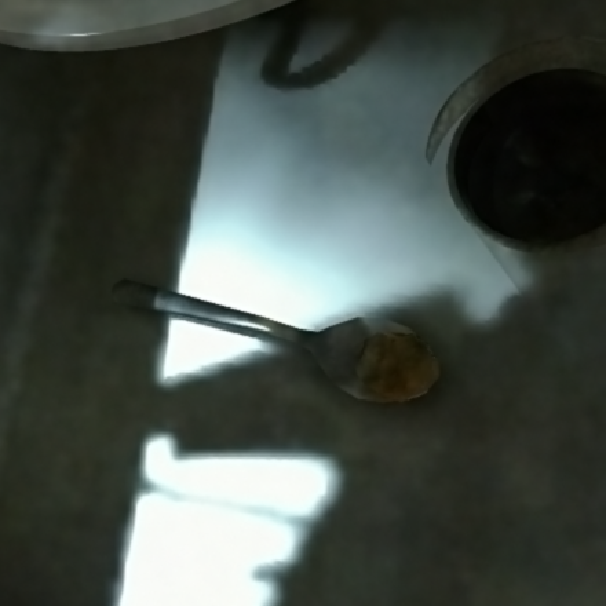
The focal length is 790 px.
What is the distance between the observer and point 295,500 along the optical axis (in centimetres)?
34.0

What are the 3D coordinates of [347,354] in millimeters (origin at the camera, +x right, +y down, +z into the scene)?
(19, 22, 343)

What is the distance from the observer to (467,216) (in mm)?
362

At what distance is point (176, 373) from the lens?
391 millimetres

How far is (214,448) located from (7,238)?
17.5 centimetres

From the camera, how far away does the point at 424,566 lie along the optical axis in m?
0.308

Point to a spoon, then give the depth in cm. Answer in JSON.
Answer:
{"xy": [386, 353], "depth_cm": 32.8}

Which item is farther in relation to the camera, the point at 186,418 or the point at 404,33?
the point at 404,33

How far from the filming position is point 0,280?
0.431 meters

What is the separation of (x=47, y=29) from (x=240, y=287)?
22.1 centimetres

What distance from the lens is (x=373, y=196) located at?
0.383 meters

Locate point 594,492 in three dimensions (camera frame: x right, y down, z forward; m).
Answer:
(0.108, 0.070, 0.293)

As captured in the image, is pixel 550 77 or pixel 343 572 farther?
pixel 550 77

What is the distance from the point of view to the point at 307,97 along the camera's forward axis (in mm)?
423

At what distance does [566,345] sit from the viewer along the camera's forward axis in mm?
318

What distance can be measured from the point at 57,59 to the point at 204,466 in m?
0.272

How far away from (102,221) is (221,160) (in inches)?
3.09

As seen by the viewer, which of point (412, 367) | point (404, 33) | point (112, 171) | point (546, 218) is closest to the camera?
point (412, 367)
